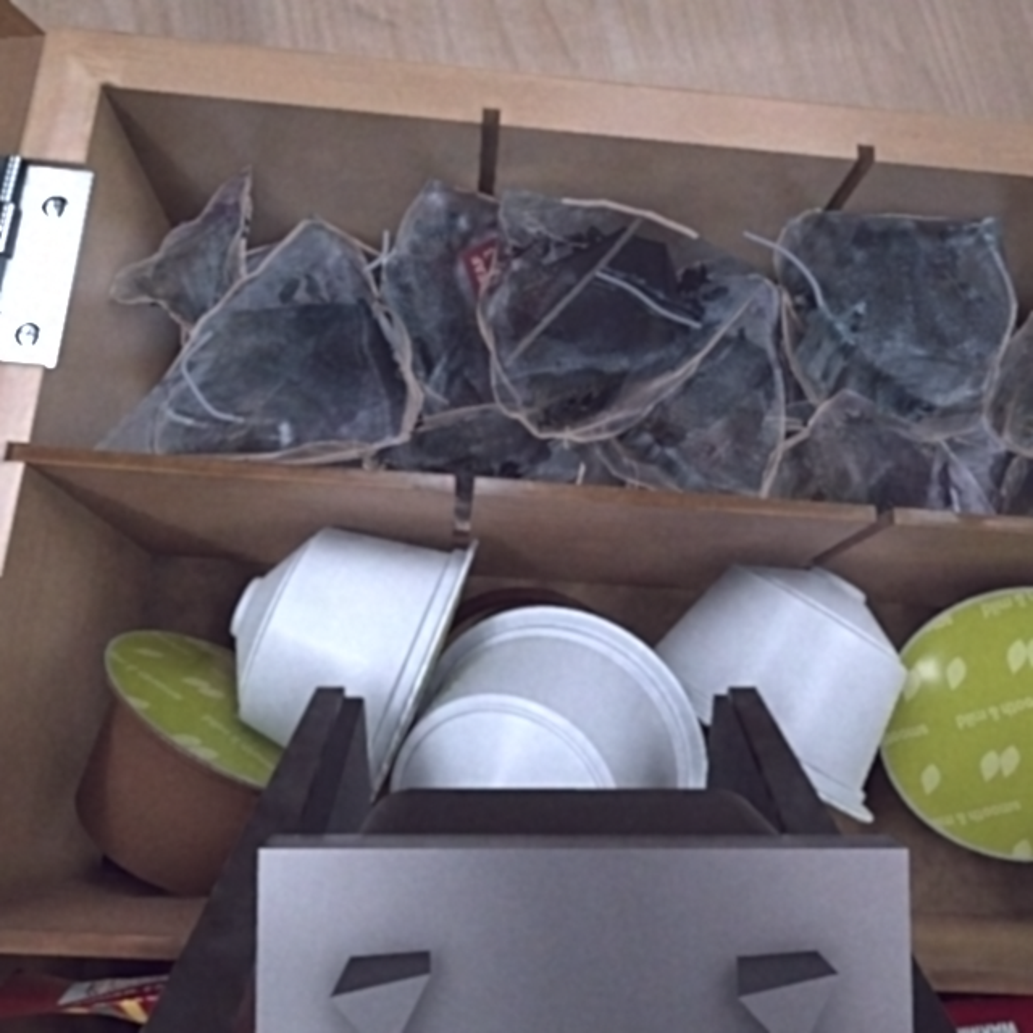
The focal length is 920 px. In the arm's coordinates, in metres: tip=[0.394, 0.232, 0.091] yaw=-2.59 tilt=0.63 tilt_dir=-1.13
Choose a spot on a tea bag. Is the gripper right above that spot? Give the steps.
Tea bag: at (906, 275)
Going straight down, the gripper lands at: (517, 760)
Error right in the picture ≈ 0.074 m
Error up in the picture ≈ 0.091 m
Picture right, in the arm's axes = (cos(yaw), sin(yaw)) = (cos(-2.59), sin(-2.59)) = (-0.852, -0.524)
Picture up, in the arm's axes = (-sin(yaw), cos(yaw)) = (0.524, -0.852)
Move = error right · picture right + error up · picture up = 0.074 · (-0.852, -0.524) + 0.091 · (0.524, -0.852) = (-0.015, -0.116) m
New position = tip + move = (0.394, 0.232) + (-0.015, -0.116) = (0.379, 0.116) m
Distance to move = √((-0.015)² + (-0.116)²) = 0.117 m
Lined up (within 0.02 m)? 0.117 ≥ 0.02, so no
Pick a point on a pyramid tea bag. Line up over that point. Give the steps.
Pyramid tea bag: at (575, 334)
Going straight down, the gripper lands at: (517, 760)
Error right in the picture ≈ 0.008 m
Error up in the picture ≈ 0.072 m
Picture right, in the arm's axes = (cos(yaw), sin(yaw)) = (cos(-2.59), sin(-2.59)) = (-0.852, -0.524)
Picture up, in the arm's axes = (-sin(yaw), cos(yaw)) = (0.524, -0.852)
Move = error right · picture right + error up · picture up = 0.008 · (-0.852, -0.524) + 0.072 · (0.524, -0.852) = (0.031, -0.066) m
New position = tip + move = (0.394, 0.232) + (0.031, -0.066) = (0.425, 0.166) m
Distance to move = √(0.031² + (-0.066)²) = 0.073 m
Lined up before moving (within 0.02 m)? 0.073 ≥ 0.02, so no
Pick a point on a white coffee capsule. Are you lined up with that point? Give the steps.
White coffee capsule: at (313, 620)
Going straight down, the gripper lands at: (517, 760)
Error right in the picture ≈ -0.036 m
Error up in the picture ≈ 0.022 m
Picture right, in the arm's axes = (cos(yaw), sin(yaw)) = (cos(-2.59), sin(-2.59)) = (-0.852, -0.524)
Picture up, in the arm's axes = (-sin(yaw), cos(yaw)) = (0.524, -0.852)
Move = error right · picture right + error up · picture up = -0.036 · (-0.852, -0.524) + 0.022 · (0.524, -0.852) = (0.042, 0.000) m
New position = tip + move = (0.394, 0.232) + (0.042, 0.000) = (0.436, 0.232) m
Distance to move = √(0.042² + 0.000²) = 0.042 m
Lined up (within 0.02 m)? 0.042 ≥ 0.02, so no
